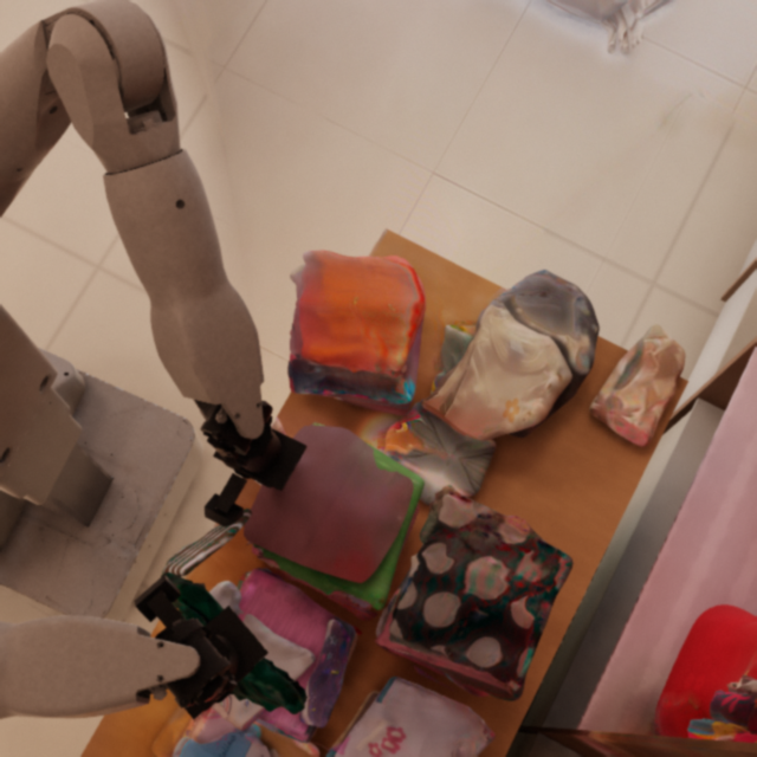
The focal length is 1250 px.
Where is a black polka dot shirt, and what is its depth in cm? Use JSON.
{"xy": [492, 581], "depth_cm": 166.4}
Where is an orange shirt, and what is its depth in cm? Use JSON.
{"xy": [342, 303], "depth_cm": 192.2}
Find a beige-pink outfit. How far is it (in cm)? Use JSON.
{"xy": [619, 399], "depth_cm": 204.6}
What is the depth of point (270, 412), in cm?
145.8
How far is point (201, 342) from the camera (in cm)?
137.8
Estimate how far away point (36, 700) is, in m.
1.130
